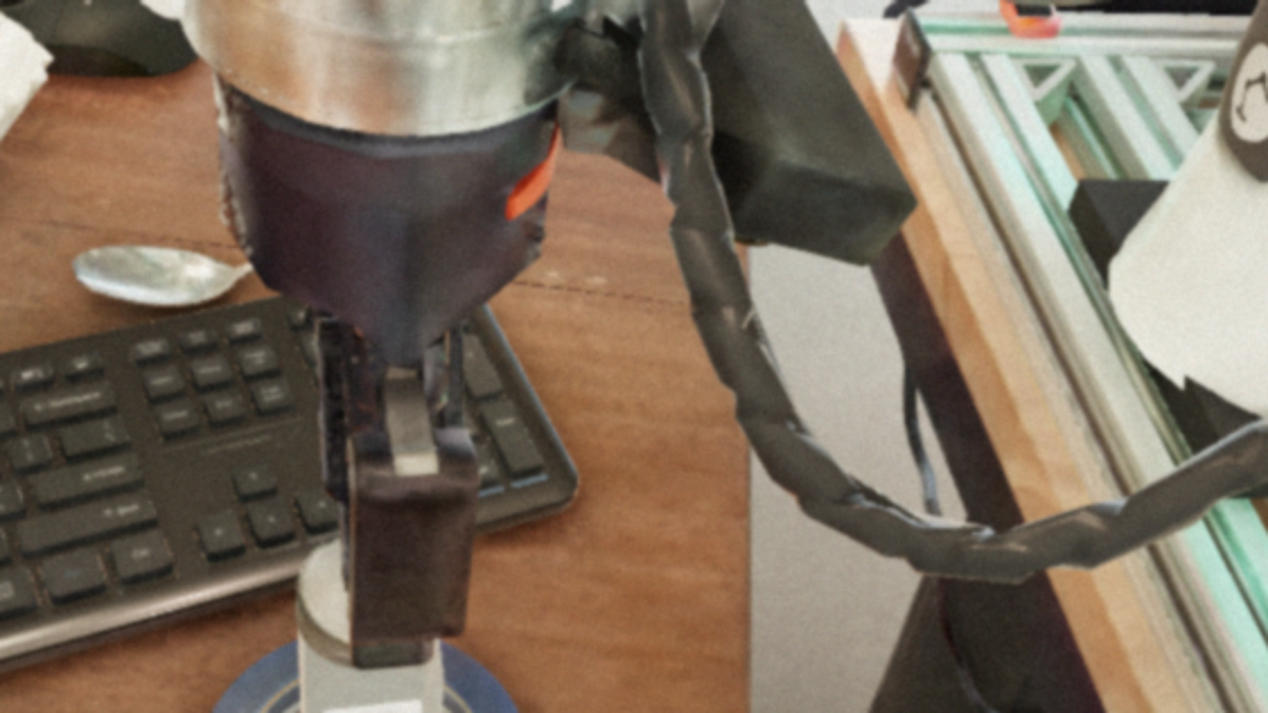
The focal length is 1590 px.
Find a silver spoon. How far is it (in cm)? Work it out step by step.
Pixel: (204, 283)
Opposite edges: (72, 264), (232, 287)
Size in pixels = √((232 - 72)² + (287 - 264)²) = 162 px
Actual size ≈ 6.7 cm
Distance = focal length · actual size / size in pixels = 1590 · 6.7 / 162 = 65.8 cm
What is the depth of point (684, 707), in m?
0.586
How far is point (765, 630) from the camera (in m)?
1.583
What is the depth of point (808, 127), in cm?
32.8
